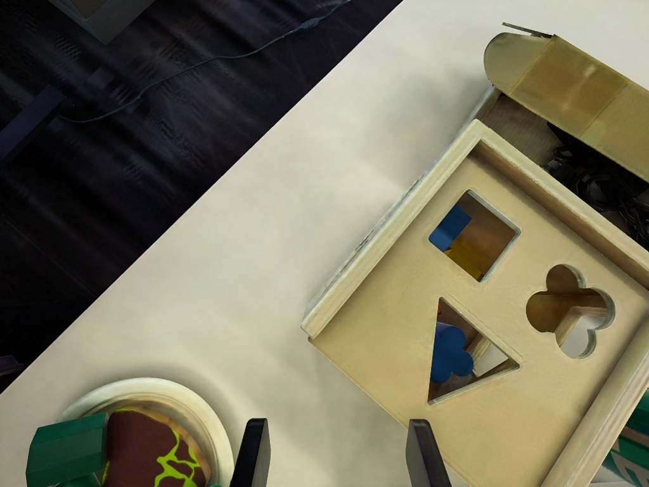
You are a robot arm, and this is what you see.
the green block at (49, 465)–the cardboard box at (572, 103) distance (millimetres) = 419
depth to the point at (224, 56) (millimetres) = 1129
the green block at (49, 465) depth (from camera) (millimetres) = 198
larger camera distance the cardboard box at (572, 103) or the point at (558, 378) = cardboard box at (572, 103)
direct distance the point at (558, 378)–the point at (224, 56) (millimetres) = 1346
estimated depth of the point at (0, 184) (millimetres) = 1024
z offset the point at (85, 278) from the point at (514, 272) (millimetres) = 838
distant one of the point at (222, 130), the point at (591, 472) = point at (222, 130)
